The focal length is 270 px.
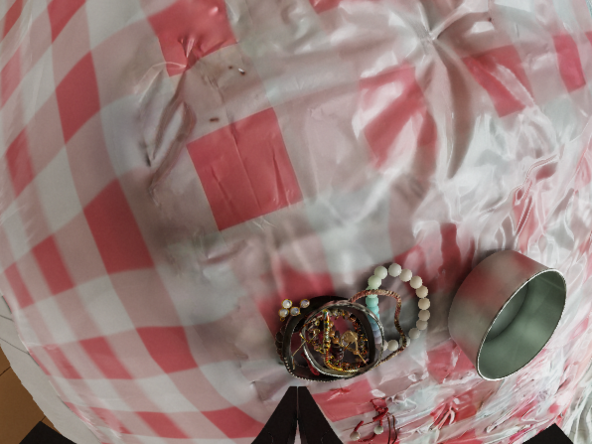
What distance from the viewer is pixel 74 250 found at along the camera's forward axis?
181 millimetres

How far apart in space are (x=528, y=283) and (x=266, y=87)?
28.1 cm

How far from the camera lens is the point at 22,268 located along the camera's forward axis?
7.42 inches

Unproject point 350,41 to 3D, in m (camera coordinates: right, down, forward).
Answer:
(0.036, -0.118, 0.144)

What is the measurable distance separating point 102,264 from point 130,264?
33mm

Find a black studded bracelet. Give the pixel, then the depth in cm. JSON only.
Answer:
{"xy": [286, 347], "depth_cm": 17.7}

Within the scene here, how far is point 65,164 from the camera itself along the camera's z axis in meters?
0.16

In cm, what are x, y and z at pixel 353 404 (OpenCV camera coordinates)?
(5.4, 17.7, 21.1)

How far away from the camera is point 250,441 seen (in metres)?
0.23

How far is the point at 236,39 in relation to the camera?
143 millimetres

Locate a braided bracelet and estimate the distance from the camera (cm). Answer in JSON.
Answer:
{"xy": [348, 334], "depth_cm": 17.5}

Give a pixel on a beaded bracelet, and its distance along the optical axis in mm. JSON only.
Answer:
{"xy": [423, 316], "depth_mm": 176}

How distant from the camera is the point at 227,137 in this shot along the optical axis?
0.16 meters

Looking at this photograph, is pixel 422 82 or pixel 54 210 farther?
pixel 54 210

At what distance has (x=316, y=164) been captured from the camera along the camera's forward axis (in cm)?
16.1

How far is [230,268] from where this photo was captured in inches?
7.03

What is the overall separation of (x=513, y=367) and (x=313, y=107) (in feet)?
0.87

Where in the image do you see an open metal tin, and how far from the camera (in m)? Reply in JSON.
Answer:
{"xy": [480, 320], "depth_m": 0.144}

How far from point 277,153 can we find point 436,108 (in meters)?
0.11

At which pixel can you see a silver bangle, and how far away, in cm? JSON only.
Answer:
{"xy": [319, 369], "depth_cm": 17.8}

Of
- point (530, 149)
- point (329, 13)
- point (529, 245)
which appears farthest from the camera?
point (529, 245)

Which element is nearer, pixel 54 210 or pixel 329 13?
pixel 329 13
